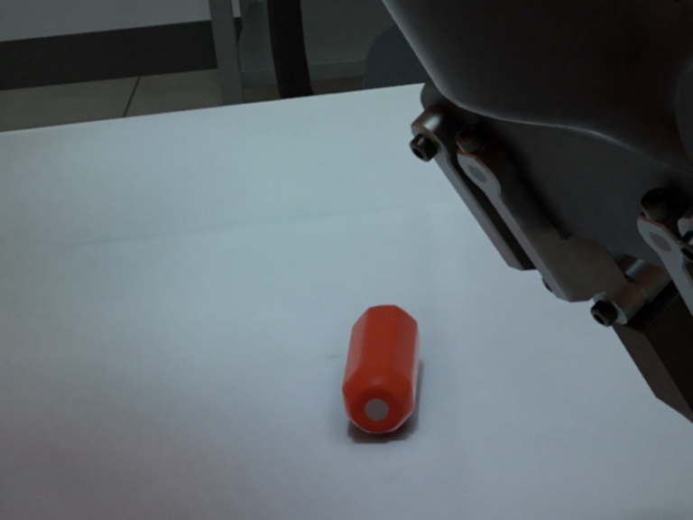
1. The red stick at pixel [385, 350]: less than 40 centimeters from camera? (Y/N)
N
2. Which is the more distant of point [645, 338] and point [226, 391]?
My answer is point [226, 391].
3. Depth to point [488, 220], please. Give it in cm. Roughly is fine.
It's roughly 42 centimeters from the lens.
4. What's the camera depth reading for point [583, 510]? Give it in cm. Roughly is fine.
That's 48 centimeters.
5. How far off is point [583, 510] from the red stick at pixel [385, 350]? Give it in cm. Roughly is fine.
8 centimeters or so.
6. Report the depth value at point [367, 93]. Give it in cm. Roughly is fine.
It's roughly 80 centimeters from the lens.
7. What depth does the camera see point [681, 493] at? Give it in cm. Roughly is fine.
48 centimeters, roughly.
